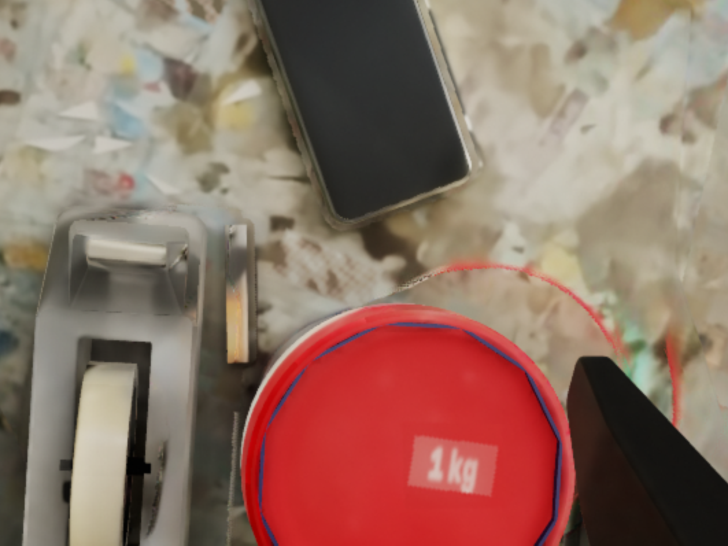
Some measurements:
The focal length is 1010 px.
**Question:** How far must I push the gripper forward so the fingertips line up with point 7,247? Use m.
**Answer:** Roughly 0.276m

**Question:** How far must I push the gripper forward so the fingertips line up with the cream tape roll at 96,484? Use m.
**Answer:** Roughly 0.139m

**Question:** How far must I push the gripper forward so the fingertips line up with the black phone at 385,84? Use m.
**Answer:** Roughly 0.337m

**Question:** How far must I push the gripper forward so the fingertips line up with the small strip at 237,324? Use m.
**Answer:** Roughly 0.256m

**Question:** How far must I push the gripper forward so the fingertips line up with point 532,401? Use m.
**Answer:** Roughly 0.169m

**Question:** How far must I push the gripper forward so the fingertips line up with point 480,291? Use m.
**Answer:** Roughly 0.281m

